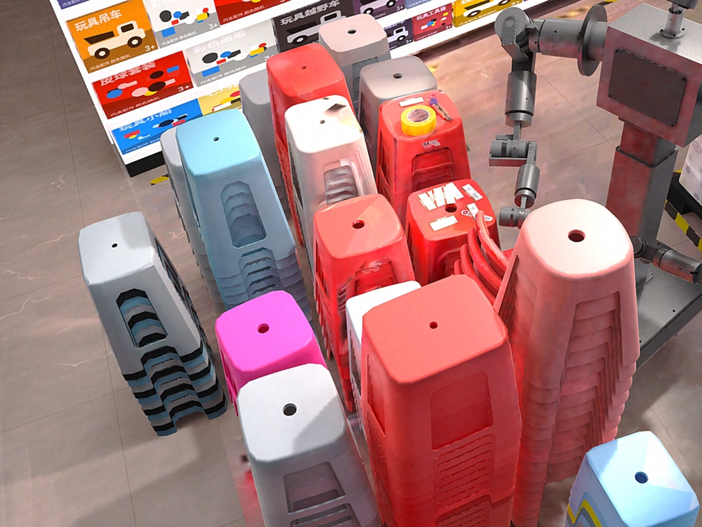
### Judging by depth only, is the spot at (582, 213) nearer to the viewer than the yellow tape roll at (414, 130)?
Yes.

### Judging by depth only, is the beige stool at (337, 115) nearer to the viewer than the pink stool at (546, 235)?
No.

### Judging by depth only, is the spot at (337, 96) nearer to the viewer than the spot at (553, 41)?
No.

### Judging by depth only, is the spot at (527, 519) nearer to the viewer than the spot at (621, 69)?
No.

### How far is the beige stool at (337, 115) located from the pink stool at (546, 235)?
1.20 metres.

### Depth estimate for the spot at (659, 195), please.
2.62 metres.

